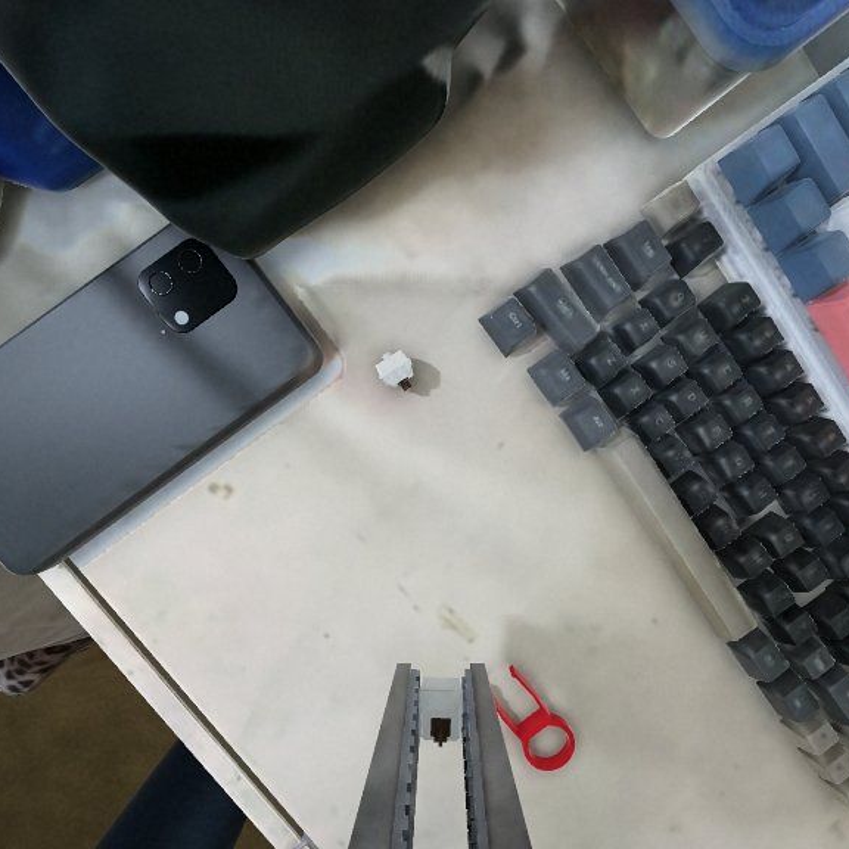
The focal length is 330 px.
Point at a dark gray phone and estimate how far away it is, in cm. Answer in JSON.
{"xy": [47, 466], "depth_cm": 14.0}
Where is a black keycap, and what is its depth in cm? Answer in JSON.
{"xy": [742, 348], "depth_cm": 15.7}
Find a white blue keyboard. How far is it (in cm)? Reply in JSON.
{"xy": [808, 198], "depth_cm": 13.1}
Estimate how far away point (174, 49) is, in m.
0.08
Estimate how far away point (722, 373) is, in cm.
15.5
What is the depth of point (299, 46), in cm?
9.2
